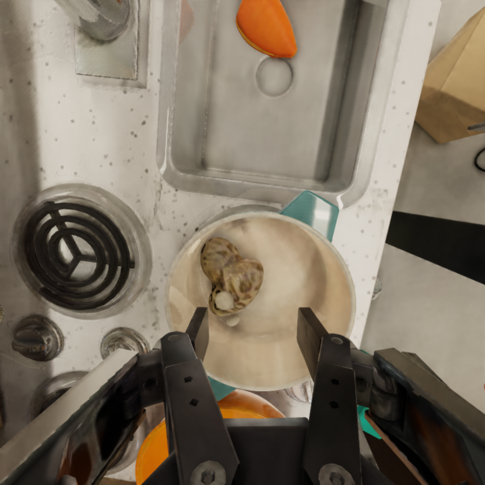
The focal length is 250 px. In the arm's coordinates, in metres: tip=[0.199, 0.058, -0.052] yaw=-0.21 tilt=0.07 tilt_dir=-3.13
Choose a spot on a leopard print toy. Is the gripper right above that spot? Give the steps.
Leopard print toy: pixel (230, 292)
Spot straight below the gripper: (254, 294)
Gap right in the image ≈ -0.017 m
Gap up in the image ≈ 0.003 m
Image right, in the arm's axes = (cos(yaw), sin(yaw)) = (cos(-0.21), sin(-0.21)) = (0.978, -0.208)
Image up, in the arm's axes = (-sin(yaw), cos(yaw)) = (0.208, 0.978)
Move = gap right * image right + gap up * image up = -0.017 * (0.978, -0.208) + 0.003 * (0.208, 0.978) = (-0.016, 0.006) m
New position = tip + move = (0.199, 0.058) + (-0.016, 0.006) = (0.183, 0.064) m
Distance to move = sqrt((-0.016)^2 + 0.006^2) = 0.017 m
Lined up (within 0.02 m)? 0.017 < 0.02, so yes
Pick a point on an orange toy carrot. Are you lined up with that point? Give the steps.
Orange toy carrot: pixel (258, 18)
Spot straight below the gripper: (254, 294)
Gap right in the image ≈ -0.001 m
Gap up in the image ≈ 0.237 m
Image right, in the arm's axes = (cos(yaw), sin(yaw)) = (cos(-0.21), sin(-0.21)) = (0.978, -0.208)
Image up, in the arm's axes = (-sin(yaw), cos(yaw)) = (0.208, 0.978)
Move = gap right * image right + gap up * image up = -0.001 * (0.978, -0.208) + 0.237 * (0.208, 0.978) = (0.048, 0.232) m
New position = tip + move = (0.199, 0.058) + (0.048, 0.232) = (0.247, 0.290) m
Distance to move = sqrt(0.048^2 + 0.232^2) = 0.237 m
Lined up (within 0.02 m)? 0.237 >= 0.02, so no
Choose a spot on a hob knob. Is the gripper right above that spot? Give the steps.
Hob knob: pixel (41, 342)
Spot straight below the gripper: (254, 294)
Gap right in the image ≈ -0.216 m
Gap up in the image ≈ -0.077 m
Image right, in the arm's axes = (cos(yaw), sin(yaw)) = (cos(-0.21), sin(-0.21)) = (0.978, -0.208)
Image up, in the arm's axes = (-sin(yaw), cos(yaw)) = (0.208, 0.978)
Move = gap right * image right + gap up * image up = -0.216 * (0.978, -0.208) + (-0.077) * (0.208, 0.978) = (-0.227, -0.030) m
New position = tip + move = (0.199, 0.058) + (-0.227, -0.030) = (-0.028, 0.028) m
Distance to move = sqrt((-0.227)^2 + (-0.030)^2) = 0.229 m
Lined up (within 0.02 m)? 0.229 >= 0.02, so no
